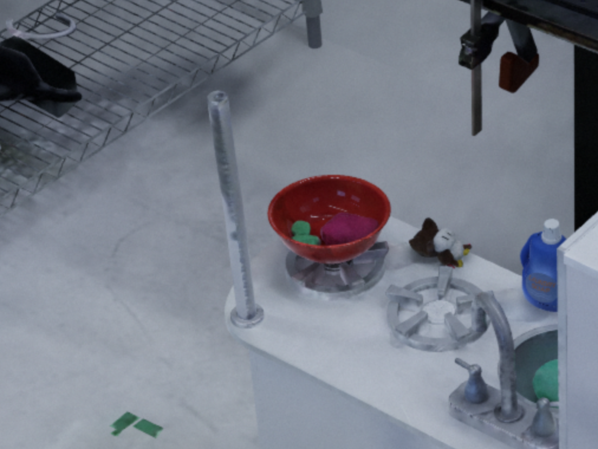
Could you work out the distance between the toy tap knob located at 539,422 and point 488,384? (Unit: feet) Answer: 0.4
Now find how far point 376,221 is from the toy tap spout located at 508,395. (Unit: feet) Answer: 1.2
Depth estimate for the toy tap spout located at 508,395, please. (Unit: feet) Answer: 9.4
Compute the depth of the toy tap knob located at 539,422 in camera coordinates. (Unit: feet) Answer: 9.3
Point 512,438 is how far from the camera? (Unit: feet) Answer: 9.4
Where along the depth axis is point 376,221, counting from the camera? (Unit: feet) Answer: 10.2
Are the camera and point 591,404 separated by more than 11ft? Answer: no
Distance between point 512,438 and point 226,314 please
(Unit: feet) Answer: 1.4
